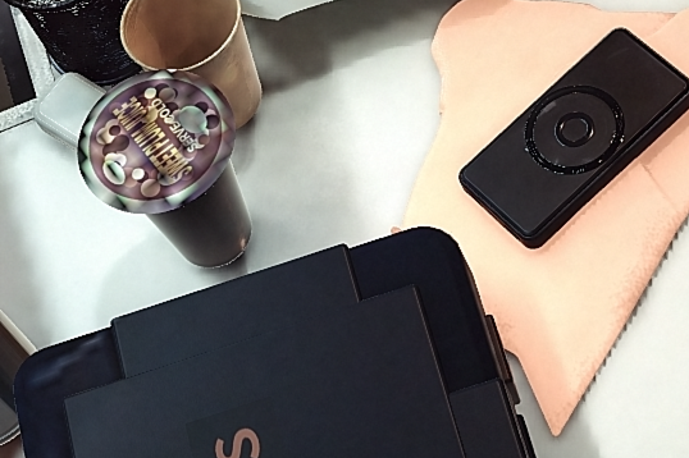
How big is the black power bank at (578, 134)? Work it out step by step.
True size ≈ 14.3 cm
Edge pixels: (491, 216), (662, 57)
Apparent size = sqrt((662 - 491)^2 + (216 - 57)^2) = 233 px
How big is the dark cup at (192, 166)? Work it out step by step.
True size ≈ 11.0 cm
Edge pixels: (97, 101), (245, 203)
Apparent size = sqrt((245 - 97)^2 + (203 - 101)^2) = 180 px
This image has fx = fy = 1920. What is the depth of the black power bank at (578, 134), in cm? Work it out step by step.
Depth = focal length * true size / apparent size = 1920 * 14.3 / 233 = 117.8 cm
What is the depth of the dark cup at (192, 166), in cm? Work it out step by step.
Depth = focal length * true size / apparent size = 1920 * 11.0 / 180 = 117.3 cm
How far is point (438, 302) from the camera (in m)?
1.065
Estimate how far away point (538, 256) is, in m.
1.157
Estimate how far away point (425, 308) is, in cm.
106.5
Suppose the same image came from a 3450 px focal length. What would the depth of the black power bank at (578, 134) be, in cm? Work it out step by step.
Depth = focal length * true size / apparent size = 3450 * 14.3 / 233 = 211.7 cm
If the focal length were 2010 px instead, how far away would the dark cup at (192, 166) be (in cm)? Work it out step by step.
Depth = focal length * true size / apparent size = 2010 * 11.0 / 180 = 122.8 cm
